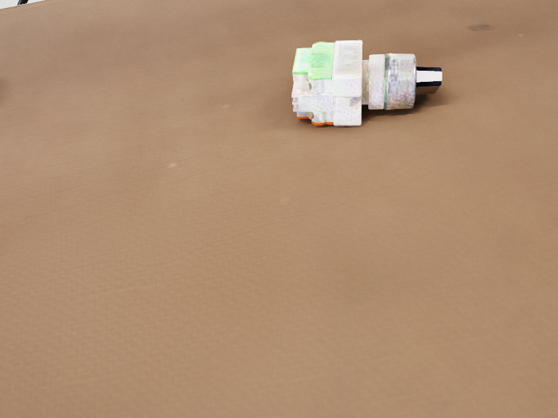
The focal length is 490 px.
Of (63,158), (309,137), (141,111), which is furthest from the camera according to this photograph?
(141,111)

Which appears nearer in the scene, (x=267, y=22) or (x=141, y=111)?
(x=141, y=111)

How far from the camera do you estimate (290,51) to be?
32.2cm

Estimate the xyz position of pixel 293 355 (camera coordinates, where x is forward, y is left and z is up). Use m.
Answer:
(0.173, -0.005, -0.052)

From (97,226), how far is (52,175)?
5.5 centimetres

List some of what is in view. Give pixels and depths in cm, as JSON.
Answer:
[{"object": "white switch", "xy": [340, 83], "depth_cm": 23.8}]

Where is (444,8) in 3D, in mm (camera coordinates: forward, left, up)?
(331, -114, 137)

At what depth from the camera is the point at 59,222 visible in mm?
242

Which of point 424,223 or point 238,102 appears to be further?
point 238,102

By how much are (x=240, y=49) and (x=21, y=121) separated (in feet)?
0.48

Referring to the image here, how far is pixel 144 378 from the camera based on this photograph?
0.18 metres

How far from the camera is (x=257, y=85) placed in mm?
300

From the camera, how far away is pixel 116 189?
0.828ft

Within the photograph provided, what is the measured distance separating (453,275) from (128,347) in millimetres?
126

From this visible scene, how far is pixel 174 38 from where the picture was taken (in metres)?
0.36

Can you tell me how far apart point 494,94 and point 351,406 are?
0.18m

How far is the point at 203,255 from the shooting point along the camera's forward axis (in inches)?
8.41

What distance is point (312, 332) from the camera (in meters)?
0.18
